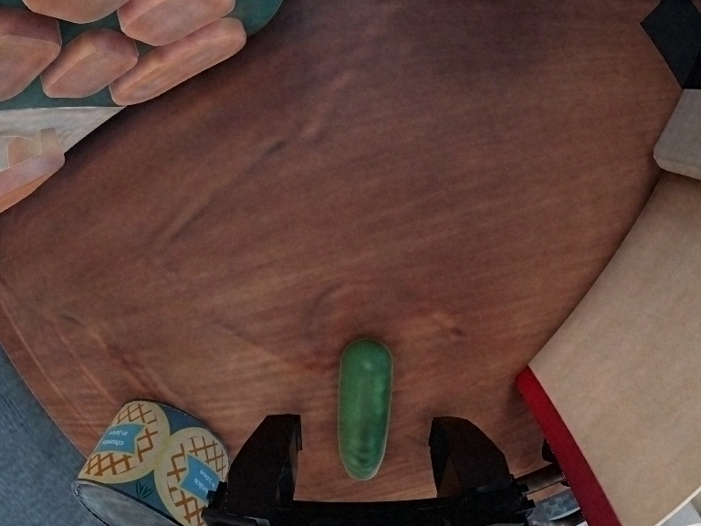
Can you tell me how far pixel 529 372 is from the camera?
0.123 meters

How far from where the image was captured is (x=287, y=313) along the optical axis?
4.67 inches

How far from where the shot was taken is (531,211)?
104 mm

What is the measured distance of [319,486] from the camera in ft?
0.521

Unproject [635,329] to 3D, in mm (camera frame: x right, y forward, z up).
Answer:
(94, 86, -22)

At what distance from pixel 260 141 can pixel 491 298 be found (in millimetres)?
93

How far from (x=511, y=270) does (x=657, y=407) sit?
6.8 centimetres

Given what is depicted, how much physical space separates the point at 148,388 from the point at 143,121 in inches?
4.53

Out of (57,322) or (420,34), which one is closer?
(420,34)

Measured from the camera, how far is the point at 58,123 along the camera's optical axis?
0.207 ft

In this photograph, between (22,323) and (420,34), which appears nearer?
(420,34)

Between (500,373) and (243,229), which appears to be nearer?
(243,229)

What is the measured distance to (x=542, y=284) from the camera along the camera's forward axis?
0.375 ft

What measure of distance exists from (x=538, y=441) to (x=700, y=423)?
11.2cm

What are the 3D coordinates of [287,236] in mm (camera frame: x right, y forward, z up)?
(-20, 108, 8)

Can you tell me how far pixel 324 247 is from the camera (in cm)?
10.9

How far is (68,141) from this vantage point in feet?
0.260
